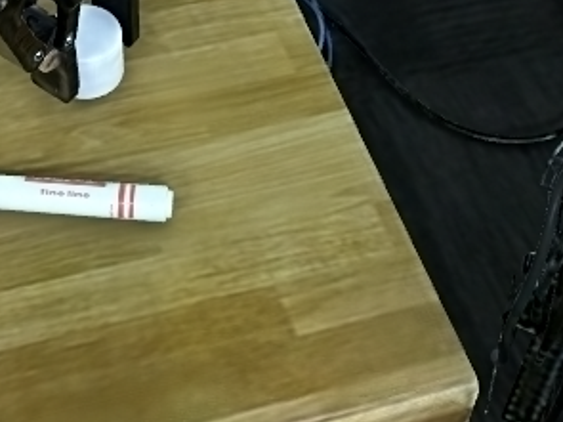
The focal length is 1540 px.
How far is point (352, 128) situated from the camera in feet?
2.264

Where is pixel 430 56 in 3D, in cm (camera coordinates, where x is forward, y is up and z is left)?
(176.8, 17.6, -17.0)

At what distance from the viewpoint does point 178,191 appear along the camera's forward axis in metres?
0.661

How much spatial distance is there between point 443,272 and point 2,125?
95.8cm

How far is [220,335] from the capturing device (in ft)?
2.029

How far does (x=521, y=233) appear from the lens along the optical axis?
1.622 meters

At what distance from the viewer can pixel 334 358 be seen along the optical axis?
616mm

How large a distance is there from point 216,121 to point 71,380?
0.483 ft

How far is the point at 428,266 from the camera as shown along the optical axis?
5.207 feet

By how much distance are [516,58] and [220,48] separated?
3.632 ft

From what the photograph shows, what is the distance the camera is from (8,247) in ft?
2.088

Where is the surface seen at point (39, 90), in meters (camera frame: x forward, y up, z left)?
(0.690, 0.054, 0.109)

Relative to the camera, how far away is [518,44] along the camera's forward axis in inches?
70.43

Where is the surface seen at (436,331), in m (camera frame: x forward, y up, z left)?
(0.628, -0.049, -0.063)

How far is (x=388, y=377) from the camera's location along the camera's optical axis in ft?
2.010

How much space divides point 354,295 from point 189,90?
129 millimetres
